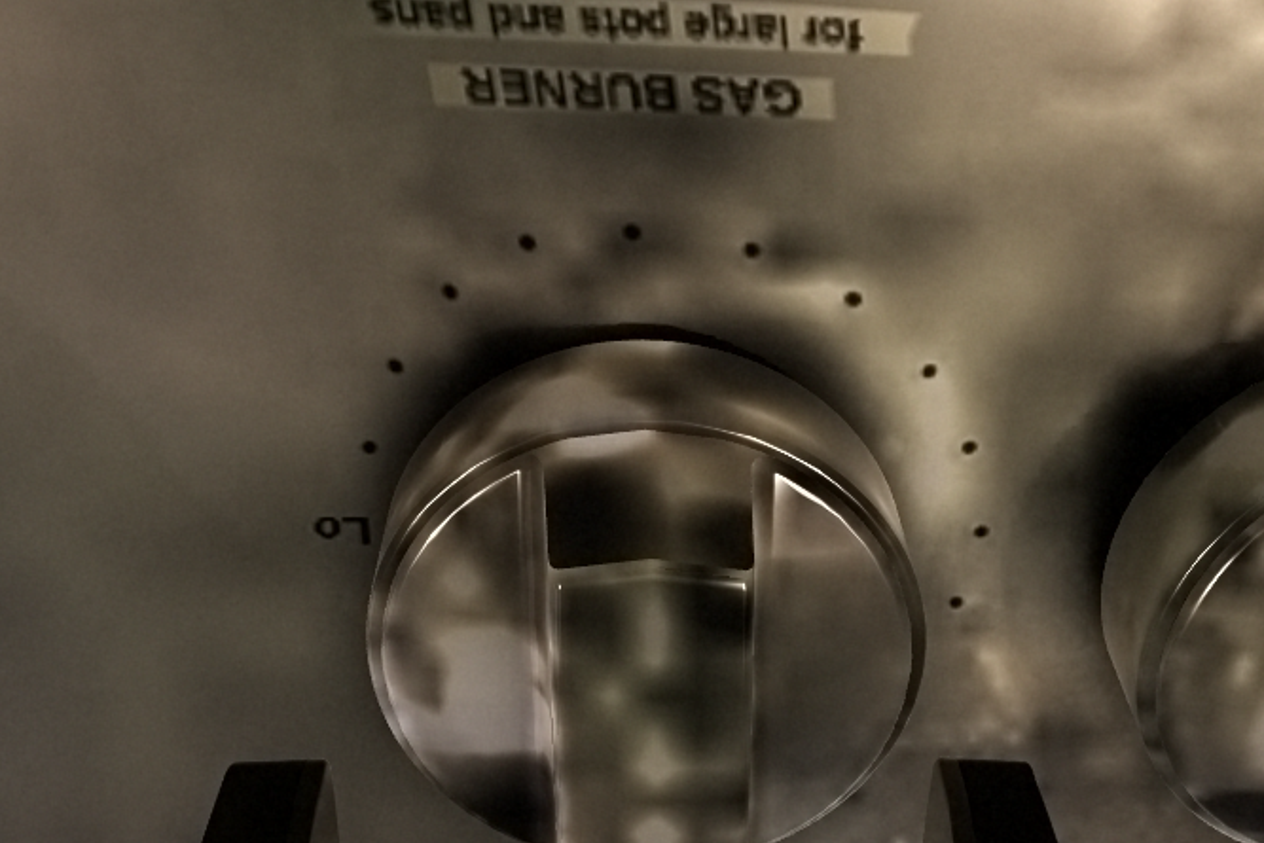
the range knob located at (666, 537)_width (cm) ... 4.9
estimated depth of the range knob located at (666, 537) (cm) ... 12.4
